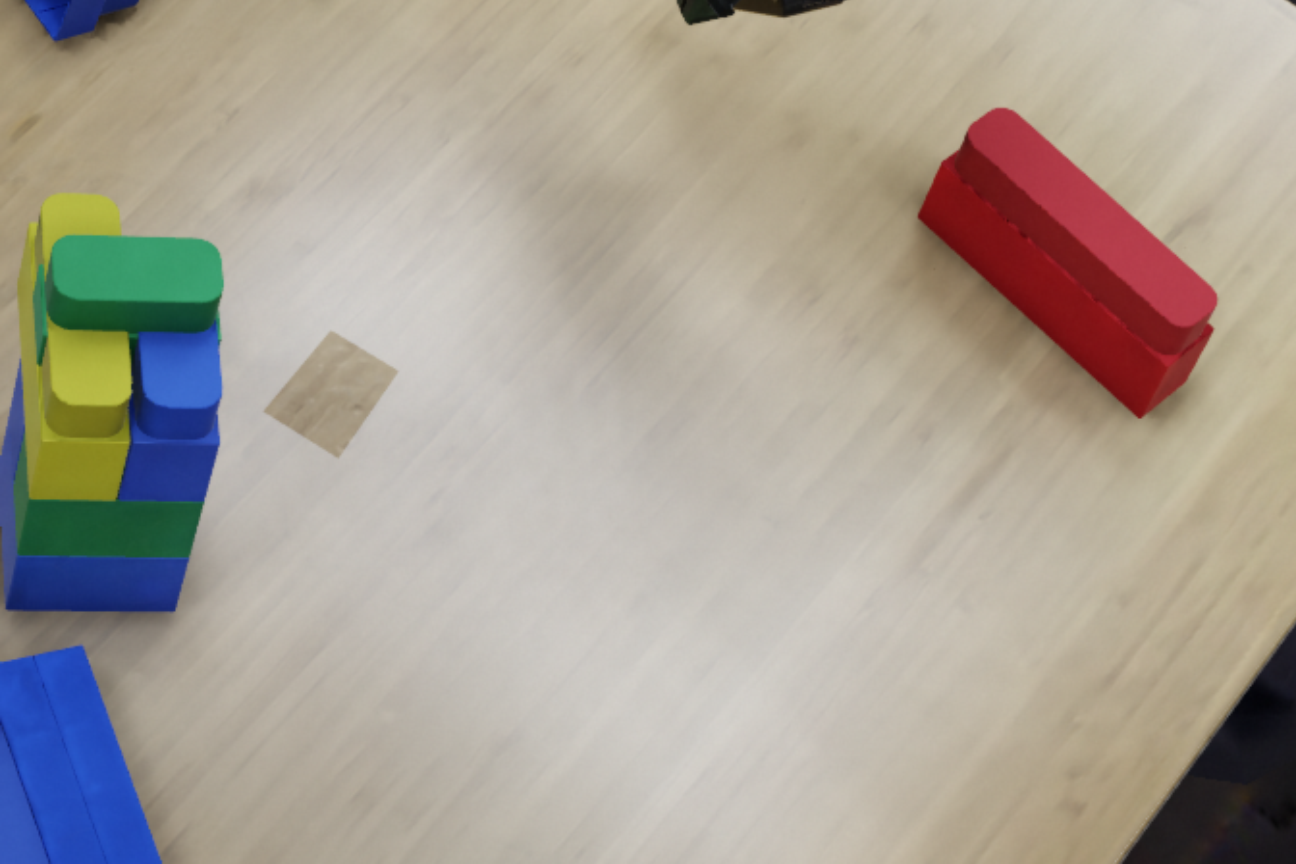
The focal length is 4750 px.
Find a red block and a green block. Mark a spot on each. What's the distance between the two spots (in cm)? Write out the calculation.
Red block: pixel (1017, 178), depth ≈ 190.6 cm
Green block: pixel (116, 301), depth ≈ 165.2 cm
Offset across the image ≈ 33.2 cm
Depth offset = 190.6 - 165.2 = 25.4 cm
Straight-line distance = √(offset across the image² + depth offset²) = √(33.2² + 25.4²) = 41.8 cm
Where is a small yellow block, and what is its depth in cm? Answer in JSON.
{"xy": [72, 440], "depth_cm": 166.1}
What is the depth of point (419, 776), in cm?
174.8
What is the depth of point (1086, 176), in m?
1.92
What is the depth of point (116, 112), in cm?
189.2
